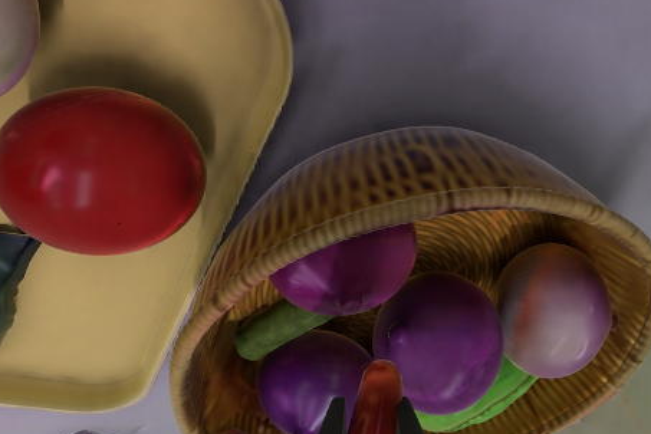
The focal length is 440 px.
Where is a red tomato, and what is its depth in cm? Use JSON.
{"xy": [79, 167], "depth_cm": 14.9}
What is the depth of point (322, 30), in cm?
18.7
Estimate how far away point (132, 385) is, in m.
0.306
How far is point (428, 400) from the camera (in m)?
0.231
